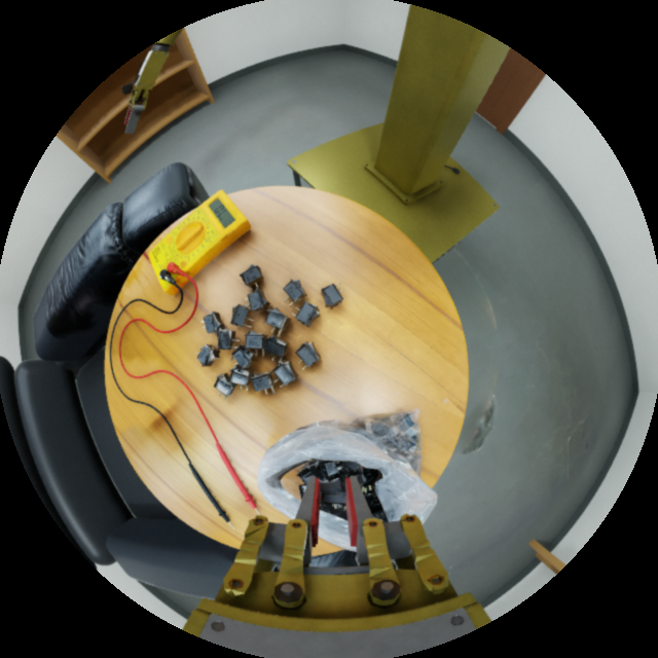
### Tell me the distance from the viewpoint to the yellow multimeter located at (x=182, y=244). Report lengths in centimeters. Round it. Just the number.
21

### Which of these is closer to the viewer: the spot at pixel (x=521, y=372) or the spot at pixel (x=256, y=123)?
spot at pixel (x=521, y=372)

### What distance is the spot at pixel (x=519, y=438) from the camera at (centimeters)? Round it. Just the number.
73

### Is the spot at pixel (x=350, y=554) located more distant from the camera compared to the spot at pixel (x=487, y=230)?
No

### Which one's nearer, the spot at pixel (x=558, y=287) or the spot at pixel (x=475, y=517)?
spot at pixel (x=475, y=517)

